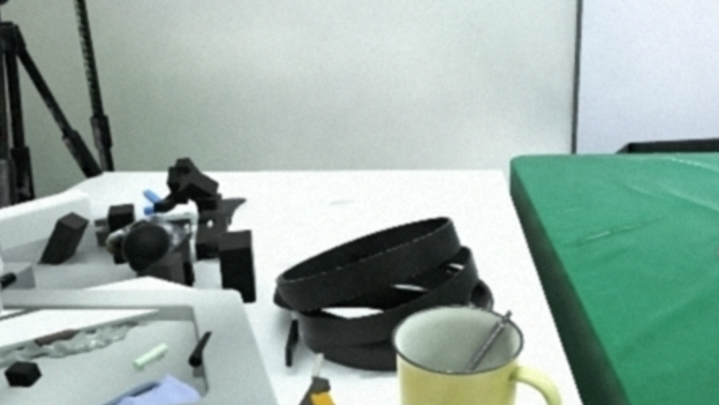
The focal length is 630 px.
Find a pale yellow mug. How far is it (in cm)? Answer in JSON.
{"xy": [438, 397], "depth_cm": 42.3}
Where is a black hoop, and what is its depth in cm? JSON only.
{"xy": [350, 281], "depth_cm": 57.1}
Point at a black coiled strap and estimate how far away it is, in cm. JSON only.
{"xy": [374, 360], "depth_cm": 56.6}
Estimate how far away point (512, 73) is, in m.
1.95
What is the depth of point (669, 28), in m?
2.00
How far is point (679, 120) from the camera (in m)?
2.08
